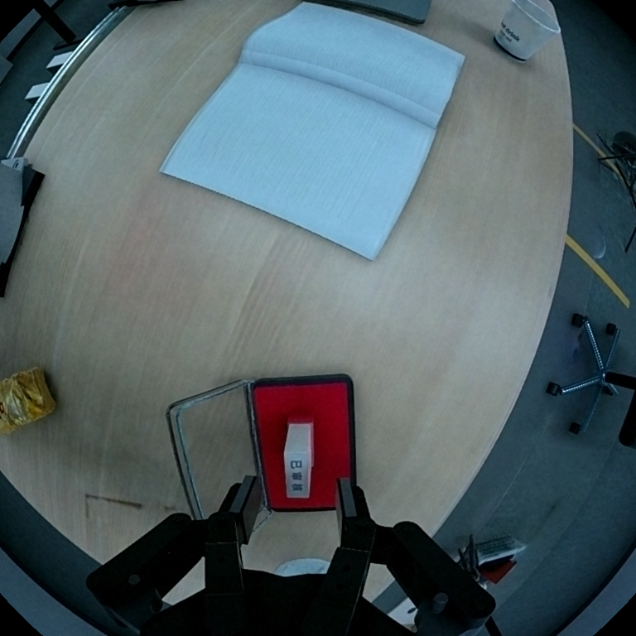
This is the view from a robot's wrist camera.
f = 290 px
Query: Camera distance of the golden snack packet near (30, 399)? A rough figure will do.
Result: Roughly 19 centimeters
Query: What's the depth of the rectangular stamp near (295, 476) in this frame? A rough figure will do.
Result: Roughly 15 centimeters
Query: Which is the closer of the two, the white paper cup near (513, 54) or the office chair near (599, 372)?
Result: The white paper cup
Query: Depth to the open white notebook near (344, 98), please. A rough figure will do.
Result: Roughly 21 centimeters
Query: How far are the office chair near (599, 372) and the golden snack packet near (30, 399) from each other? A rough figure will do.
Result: Roughly 164 centimeters
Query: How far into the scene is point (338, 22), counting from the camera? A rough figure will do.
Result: Roughly 21 centimeters
